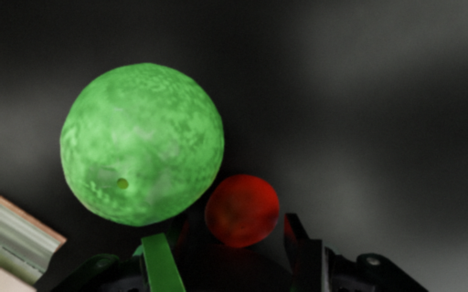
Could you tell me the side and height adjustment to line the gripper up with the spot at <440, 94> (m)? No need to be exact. Shift it 0.12 m right and 0.08 m up.
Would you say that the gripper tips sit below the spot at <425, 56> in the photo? Yes.
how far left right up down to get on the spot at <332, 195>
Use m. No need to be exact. Move 0.07 m right and 0.01 m up.
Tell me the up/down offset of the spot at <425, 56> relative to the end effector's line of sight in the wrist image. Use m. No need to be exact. Looks like 0.10 m up.
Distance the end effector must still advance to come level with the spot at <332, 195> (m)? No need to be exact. Close to 0.03 m.
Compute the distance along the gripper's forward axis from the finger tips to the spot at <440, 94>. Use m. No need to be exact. Still 0.01 m.
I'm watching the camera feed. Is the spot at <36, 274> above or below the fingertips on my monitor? In the camera image, the spot at <36, 274> is below the fingertips.
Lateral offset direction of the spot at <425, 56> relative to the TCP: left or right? Right!
